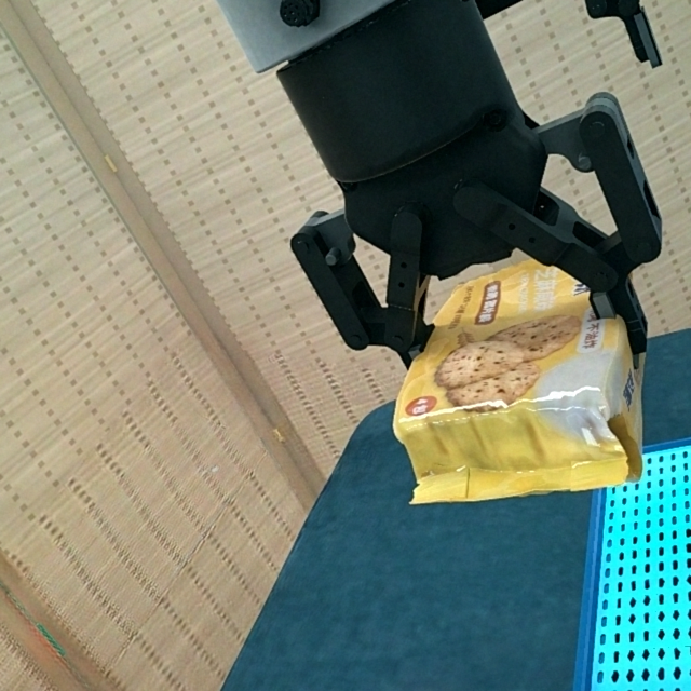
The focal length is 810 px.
Euclidean the blue basket at (612, 523)–the yellow snack pack at (477, 417): 9.8 inches
camera range to the blue basket at (612, 523): 19.7 inches
closest to lens, the spot at pixel (108, 614) or the yellow snack pack at (477, 417): the yellow snack pack at (477, 417)
depth reading for the spot at pixel (651, 95): 49.5 inches
est. distance the spot at pixel (108, 614) to the spot at pixel (181, 276): 21.4 inches
